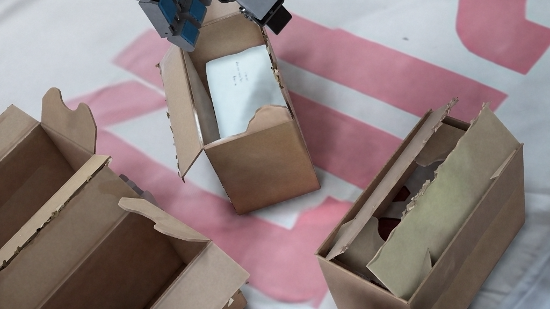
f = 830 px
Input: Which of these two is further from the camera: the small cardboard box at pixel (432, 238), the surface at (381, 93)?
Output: The surface at (381, 93)
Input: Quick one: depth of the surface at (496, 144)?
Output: 32.5 in
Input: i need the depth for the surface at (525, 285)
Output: 35.3 in
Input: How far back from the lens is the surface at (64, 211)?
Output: 35.1 in
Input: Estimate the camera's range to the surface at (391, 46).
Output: 45.9 in
